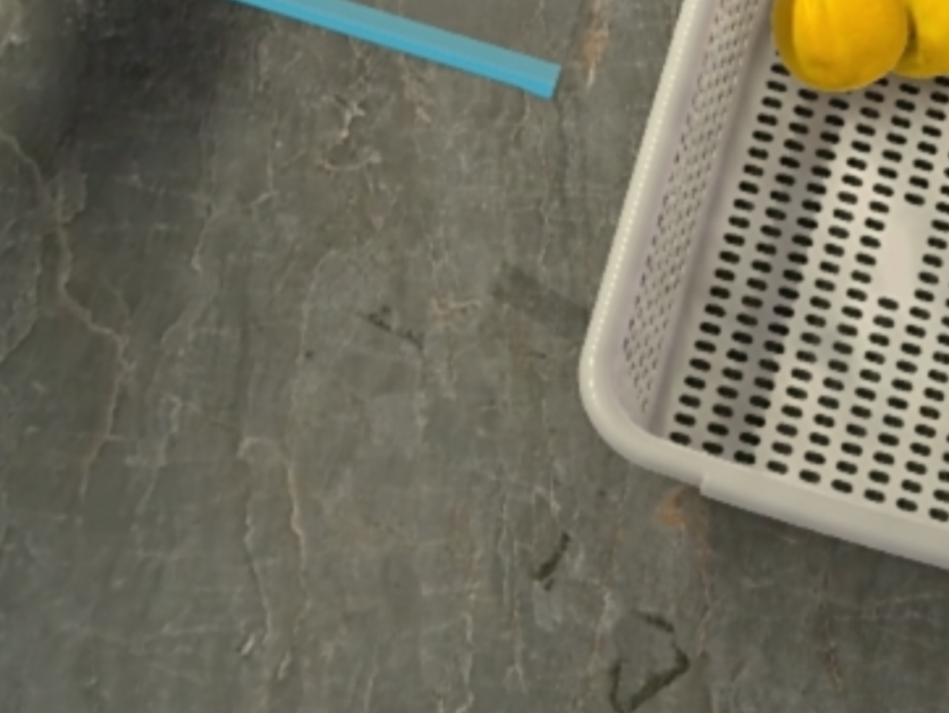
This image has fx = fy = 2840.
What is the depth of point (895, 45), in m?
1.358
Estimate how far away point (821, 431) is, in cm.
133.5
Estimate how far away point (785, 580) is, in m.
1.316
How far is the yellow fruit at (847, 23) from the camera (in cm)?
135.6
